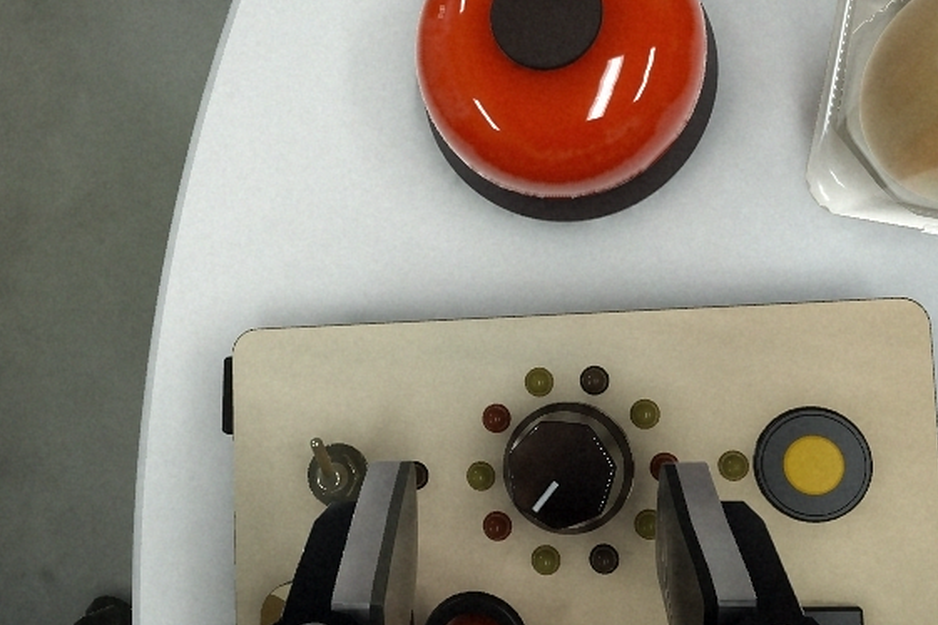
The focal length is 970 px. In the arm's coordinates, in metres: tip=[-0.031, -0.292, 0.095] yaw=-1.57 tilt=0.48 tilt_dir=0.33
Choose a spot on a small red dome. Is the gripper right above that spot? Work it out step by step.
Small red dome: at (520, 39)
Going straight down, the gripper lands at: (560, 482)
Gap right in the image ≈ -0.008 m
Gap up in the image ≈ 0.089 m
Image right, in the arm's axes = (cos(yaw), sin(yaw)) = (cos(-1.57), sin(-1.57)) = (0.001, -1.000)
Image up, in the arm's axes = (-sin(yaw), cos(yaw)) = (1.000, 0.001)
Move = gap right * image right + gap up * image up = -0.008 * (0.001, -1.000) + 0.089 * (1.000, 0.001) = (0.089, 0.008) m
New position = tip + move = (-0.031, -0.292) + (0.089, 0.008) = (0.058, -0.284) m
Length of the move = sqrt(0.089^2 + 0.008^2) = 0.089 m
Lined up (within 0.02 m)? 0.089 >= 0.02, so no
